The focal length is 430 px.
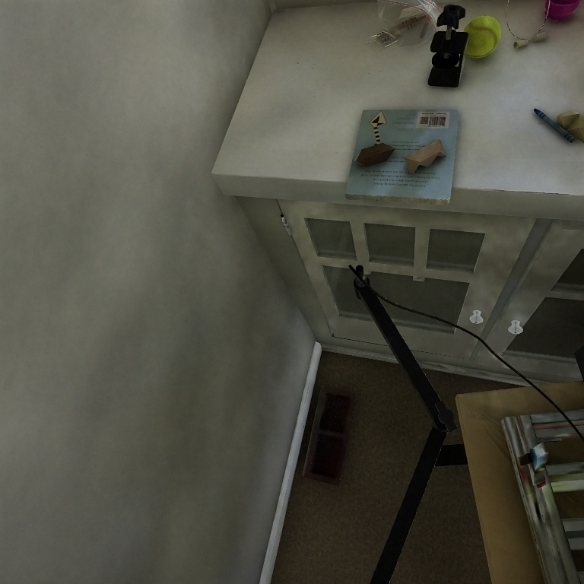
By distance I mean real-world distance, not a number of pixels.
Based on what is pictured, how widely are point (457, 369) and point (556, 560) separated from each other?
0.99 m

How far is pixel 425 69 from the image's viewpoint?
0.79 metres

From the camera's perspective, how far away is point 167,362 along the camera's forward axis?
73.3cm

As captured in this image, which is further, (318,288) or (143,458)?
(318,288)

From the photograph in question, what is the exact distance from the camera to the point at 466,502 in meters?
1.41

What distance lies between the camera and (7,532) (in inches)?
18.72

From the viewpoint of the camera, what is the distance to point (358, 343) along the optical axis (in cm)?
160.9

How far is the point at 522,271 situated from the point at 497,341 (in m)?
0.40

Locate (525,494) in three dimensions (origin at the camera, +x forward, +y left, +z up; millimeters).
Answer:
(645, -349, -303)

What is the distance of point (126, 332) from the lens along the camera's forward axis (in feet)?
2.05

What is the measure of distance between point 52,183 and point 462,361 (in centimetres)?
139.3

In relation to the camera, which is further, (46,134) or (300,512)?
(300,512)

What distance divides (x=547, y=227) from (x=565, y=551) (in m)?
0.50

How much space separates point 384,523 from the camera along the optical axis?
4.697 feet

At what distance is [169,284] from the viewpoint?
0.71m

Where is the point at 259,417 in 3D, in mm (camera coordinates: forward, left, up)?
(1191, 89, -345)
